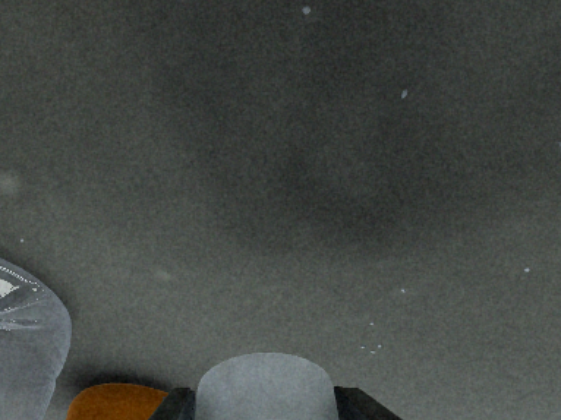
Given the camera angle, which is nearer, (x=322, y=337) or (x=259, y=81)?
(x=259, y=81)

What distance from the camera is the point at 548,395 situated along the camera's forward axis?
0.613ft

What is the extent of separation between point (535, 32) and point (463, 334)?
0.317 ft

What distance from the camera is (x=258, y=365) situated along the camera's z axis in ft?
0.344

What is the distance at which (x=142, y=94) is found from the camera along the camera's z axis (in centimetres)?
10.8

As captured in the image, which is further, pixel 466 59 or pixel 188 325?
pixel 188 325

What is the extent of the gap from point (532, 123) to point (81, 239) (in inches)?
4.41

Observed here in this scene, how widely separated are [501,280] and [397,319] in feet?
0.106

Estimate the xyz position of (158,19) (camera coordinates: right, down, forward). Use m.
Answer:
(-0.021, -0.033, 0.095)

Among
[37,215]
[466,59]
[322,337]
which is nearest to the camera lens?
[466,59]

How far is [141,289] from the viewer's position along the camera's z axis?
163mm

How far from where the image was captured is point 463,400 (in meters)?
0.197

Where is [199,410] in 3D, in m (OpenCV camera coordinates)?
(-0.017, 0.041, 0.106)

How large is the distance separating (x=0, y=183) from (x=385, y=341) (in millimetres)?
121

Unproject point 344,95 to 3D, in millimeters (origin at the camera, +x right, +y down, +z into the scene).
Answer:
(11, -21, 104)

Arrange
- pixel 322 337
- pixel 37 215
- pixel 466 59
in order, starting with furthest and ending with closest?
pixel 322 337, pixel 37 215, pixel 466 59

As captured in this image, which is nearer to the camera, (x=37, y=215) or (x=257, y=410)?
(x=257, y=410)

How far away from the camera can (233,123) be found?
0.365 feet

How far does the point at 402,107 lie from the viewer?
0.105 metres

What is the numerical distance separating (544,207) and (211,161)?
0.071 metres

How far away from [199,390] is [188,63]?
2.56 inches

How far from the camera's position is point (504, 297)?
147 millimetres

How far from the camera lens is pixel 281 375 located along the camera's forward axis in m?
0.103
